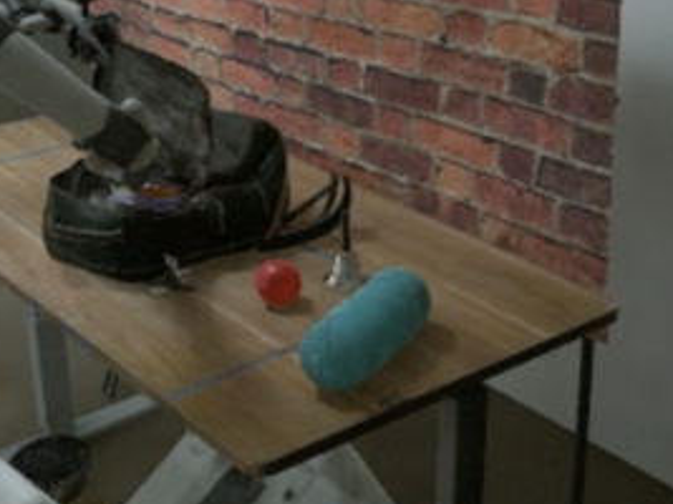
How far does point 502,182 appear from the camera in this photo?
230.6 centimetres

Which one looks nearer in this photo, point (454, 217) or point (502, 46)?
point (502, 46)

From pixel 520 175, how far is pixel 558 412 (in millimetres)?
1283

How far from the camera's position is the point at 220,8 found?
2.762 m

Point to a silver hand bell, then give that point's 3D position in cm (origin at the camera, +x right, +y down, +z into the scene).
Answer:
[349,265], at (2.1, 2.3, 217.4)

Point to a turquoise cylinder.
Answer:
[379, 303]

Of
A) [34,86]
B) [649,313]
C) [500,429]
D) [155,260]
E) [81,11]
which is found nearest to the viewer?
[34,86]

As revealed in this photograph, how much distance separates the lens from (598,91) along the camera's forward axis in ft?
6.887

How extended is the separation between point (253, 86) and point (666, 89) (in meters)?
0.895

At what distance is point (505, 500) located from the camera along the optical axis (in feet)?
10.186

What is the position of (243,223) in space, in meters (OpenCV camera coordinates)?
(-0.162, -0.050, 2.247)

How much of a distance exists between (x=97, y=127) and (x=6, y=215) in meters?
0.772

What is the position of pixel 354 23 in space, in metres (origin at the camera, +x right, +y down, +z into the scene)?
(0.033, -0.433, 2.471)

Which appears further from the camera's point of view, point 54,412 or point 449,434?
point 54,412

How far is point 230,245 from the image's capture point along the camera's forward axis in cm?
224.0

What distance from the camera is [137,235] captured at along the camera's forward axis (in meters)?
2.151

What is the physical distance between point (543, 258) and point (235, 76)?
88.5 centimetres

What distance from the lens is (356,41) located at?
2484 millimetres

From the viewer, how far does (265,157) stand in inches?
92.27
